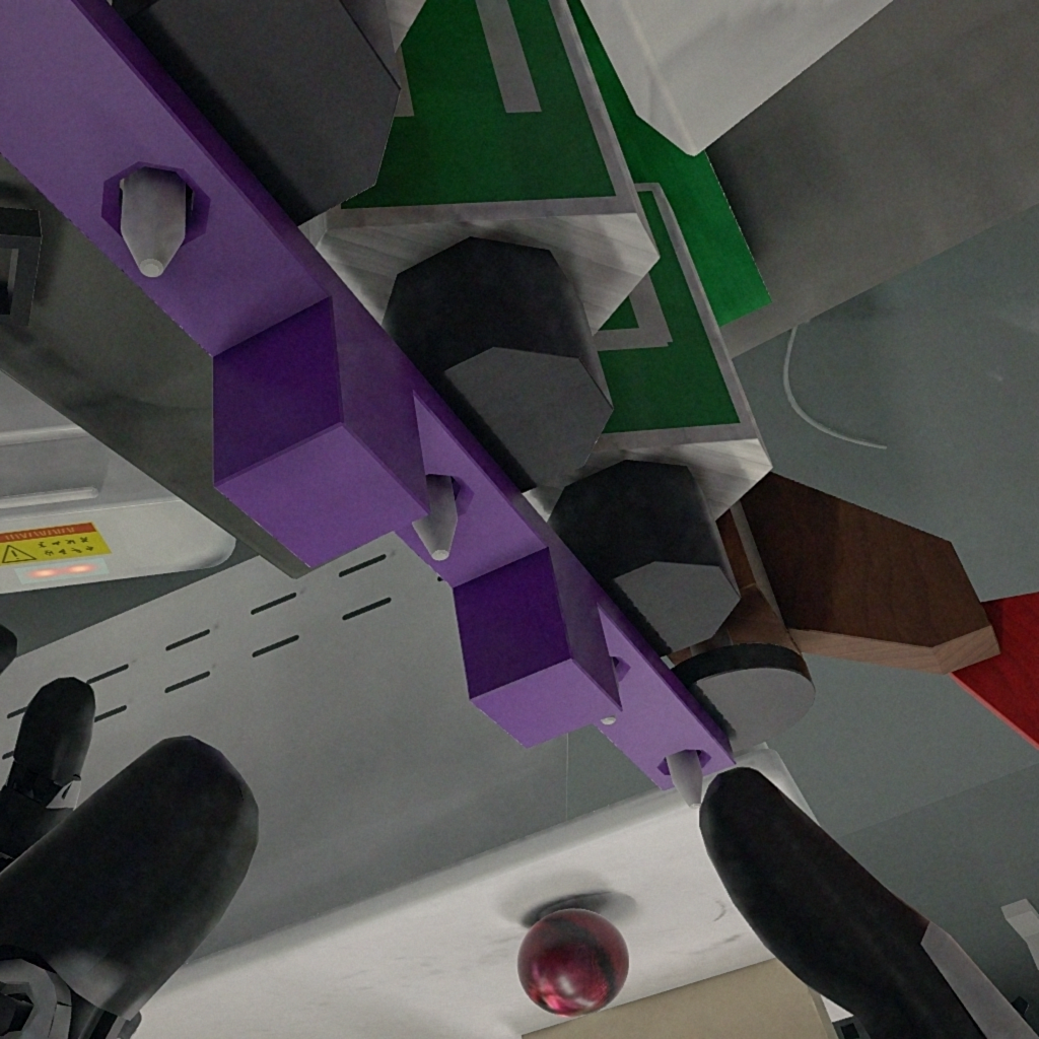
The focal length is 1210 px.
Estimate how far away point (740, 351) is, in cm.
35.2
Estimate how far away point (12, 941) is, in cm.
9.3
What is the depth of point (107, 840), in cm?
9.7
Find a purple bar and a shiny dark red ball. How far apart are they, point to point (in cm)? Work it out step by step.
Purple bar: pixel (288, 429), depth ≈ 12.4 cm
Shiny dark red ball: pixel (583, 958), depth ≈ 75.4 cm
Gap in the image plane ≈ 28.9 cm
Depth gap = 75.4 - 12.4 = 63.0 cm
Distance = sqrt(gap in the image plane^2 + depth gap^2) = sqrt(28.9^2 + 63.0^2) = 69.3 cm
